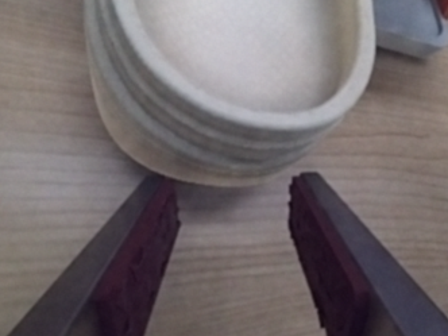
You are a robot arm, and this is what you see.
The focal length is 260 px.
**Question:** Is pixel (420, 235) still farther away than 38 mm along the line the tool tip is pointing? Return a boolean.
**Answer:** True

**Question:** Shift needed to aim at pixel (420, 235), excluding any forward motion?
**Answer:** 106 mm right; 52 mm down

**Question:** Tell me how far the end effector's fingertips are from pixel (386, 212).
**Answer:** 110 mm

